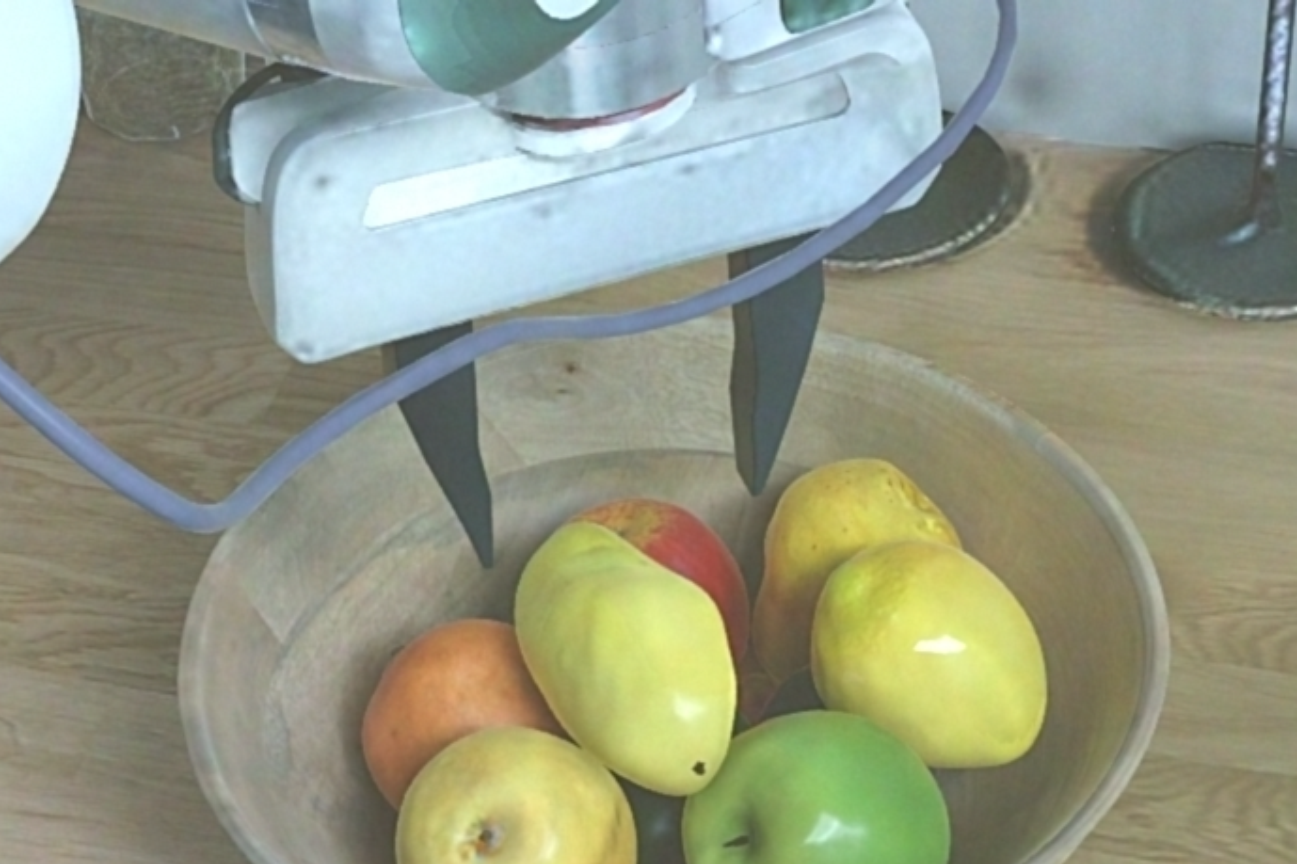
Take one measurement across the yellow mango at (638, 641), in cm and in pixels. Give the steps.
Actual size ≈ 6.2 cm
Endpoints: (576, 740), (680, 576)
Size in the image = √((680 − 576)² + (740 − 576)²) = 194 px
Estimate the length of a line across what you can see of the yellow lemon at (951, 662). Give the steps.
Actual size ≈ 8.1 cm
Endpoints: (822, 589), (1043, 715)
Size in the image = √((1043 − 822)² + (715 − 589)²) = 254 px
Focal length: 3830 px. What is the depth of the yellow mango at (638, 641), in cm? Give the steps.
Distance = focal length × actual size ÷ size in the image = 3830 × 6.2 ÷ 194 = 122.4 cm
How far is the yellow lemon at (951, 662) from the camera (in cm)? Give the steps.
Distance = focal length × actual size ÷ size in the image = 3830 × 8.1 ÷ 254 = 122.1 cm
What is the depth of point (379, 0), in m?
0.901
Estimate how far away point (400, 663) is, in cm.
127.5
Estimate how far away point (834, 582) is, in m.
1.218
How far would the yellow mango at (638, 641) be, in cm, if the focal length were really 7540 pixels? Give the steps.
Distance = focal length × actual size ÷ size in the image = 7540 × 6.2 ÷ 194 = 241.0 cm
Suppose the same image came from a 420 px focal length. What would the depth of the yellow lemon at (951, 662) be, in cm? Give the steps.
Distance = focal length × actual size ÷ size in the image = 420 × 8.1 ÷ 254 = 13.4 cm
